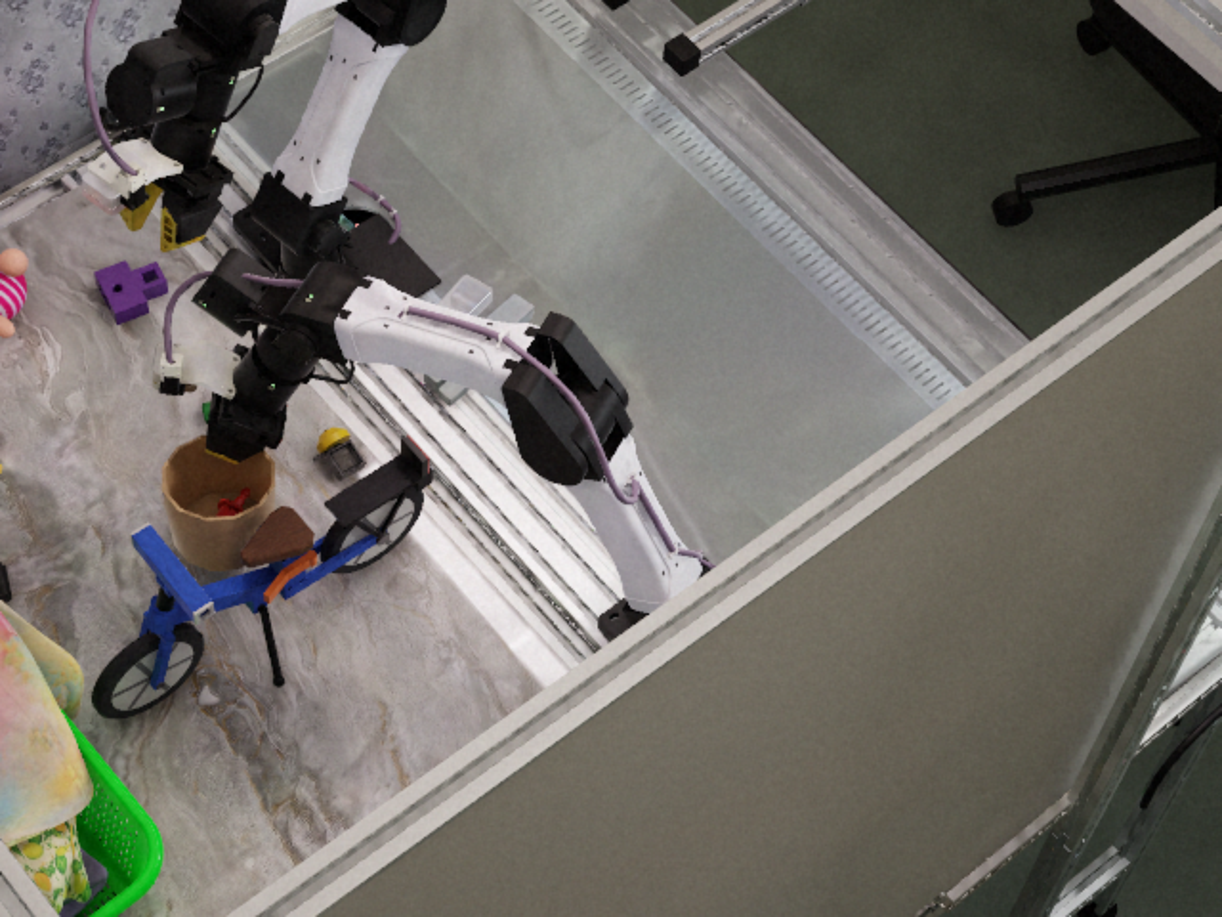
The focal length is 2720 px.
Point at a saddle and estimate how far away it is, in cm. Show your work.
Location: (272, 537)
Endpoints: (254, 567), (302, 519)
Size in the image = √((302 - 254)² + (567 - 519)²) = 68 px
Physical size ≈ 6.3 cm
Distance from the camera = focal length × physical size / size in the image = 2720 × 6.3 / 68 = 252.0 cm
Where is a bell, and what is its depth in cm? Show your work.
Location: (335, 446)
Endpoints: (322, 432), (348, 477)
Size in the image = √((348 - 322)² + (477 - 432)²) = 52 px
Physical size ≈ 5.2 cm
Distance from the camera = focal length × physical size / size in the image = 2720 × 5.2 / 52 = 272.0 cm
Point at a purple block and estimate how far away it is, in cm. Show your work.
Location: (119, 291)
Endpoints: (103, 299), (164, 275)
Size in the image = √((164 - 103)² + (299 - 275)²) = 66 px
Physical size ≈ 6.7 cm
Distance from the camera = focal length × physical size / size in the image = 2720 × 6.7 / 66 = 276.1 cm
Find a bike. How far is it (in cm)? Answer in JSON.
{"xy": [356, 539], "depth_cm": 262.3}
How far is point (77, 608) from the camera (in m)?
2.644
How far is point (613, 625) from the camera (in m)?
2.655
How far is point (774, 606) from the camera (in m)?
1.586
